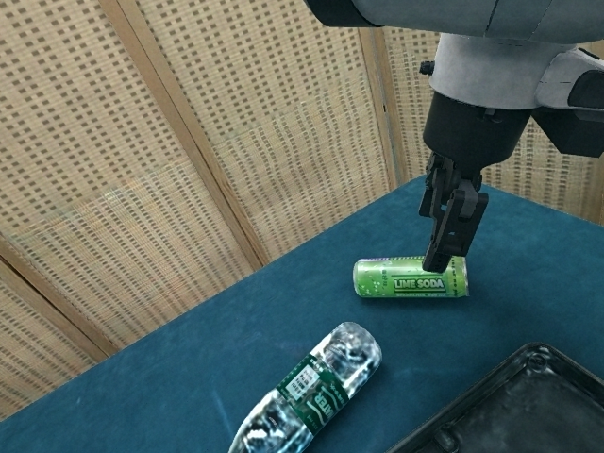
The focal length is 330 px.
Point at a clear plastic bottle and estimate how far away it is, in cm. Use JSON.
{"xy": [336, 353], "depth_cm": 36.7}
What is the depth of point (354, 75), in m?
0.863
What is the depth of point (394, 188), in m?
1.065
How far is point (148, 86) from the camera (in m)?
0.711
